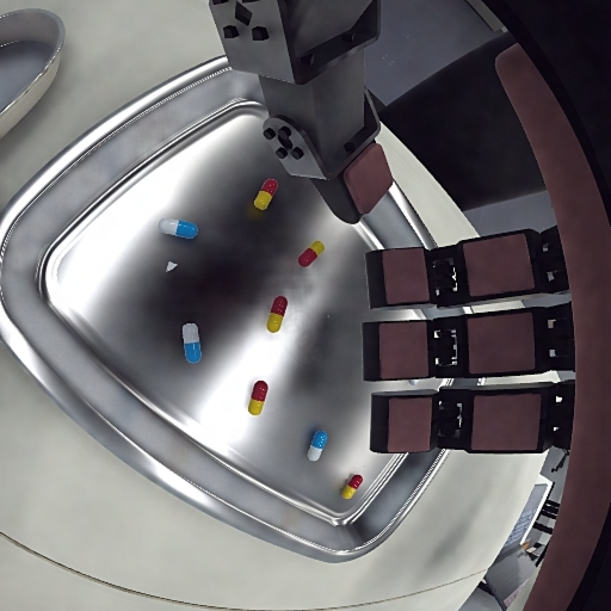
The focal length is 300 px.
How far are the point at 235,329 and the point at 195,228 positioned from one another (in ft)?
0.178

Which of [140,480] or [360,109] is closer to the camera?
[360,109]

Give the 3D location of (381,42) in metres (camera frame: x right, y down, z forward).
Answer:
(0.430, -1.492, 1.198)

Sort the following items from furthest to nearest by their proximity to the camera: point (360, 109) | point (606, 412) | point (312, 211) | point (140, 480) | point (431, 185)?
point (431, 185), point (312, 211), point (140, 480), point (360, 109), point (606, 412)

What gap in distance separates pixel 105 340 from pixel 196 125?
12.1cm

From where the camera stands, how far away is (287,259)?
161mm

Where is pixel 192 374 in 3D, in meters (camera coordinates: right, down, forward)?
(-0.056, 0.034, 0.138)

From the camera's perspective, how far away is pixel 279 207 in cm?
15.9

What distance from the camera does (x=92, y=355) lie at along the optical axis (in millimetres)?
114

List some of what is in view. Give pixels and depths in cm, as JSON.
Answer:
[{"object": "blue white capsule", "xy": [167, 227], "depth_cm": 12.5}, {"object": "red yellow capsule", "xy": [263, 386], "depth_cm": 14.6}]

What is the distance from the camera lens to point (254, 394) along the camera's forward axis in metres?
0.145

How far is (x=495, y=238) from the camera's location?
0.354 ft

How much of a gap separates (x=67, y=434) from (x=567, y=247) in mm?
178

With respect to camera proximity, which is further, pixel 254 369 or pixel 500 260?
pixel 254 369

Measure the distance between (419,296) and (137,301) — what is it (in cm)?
12.8

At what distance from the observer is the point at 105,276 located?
119mm

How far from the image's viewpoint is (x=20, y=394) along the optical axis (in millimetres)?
96

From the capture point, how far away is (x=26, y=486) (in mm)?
90
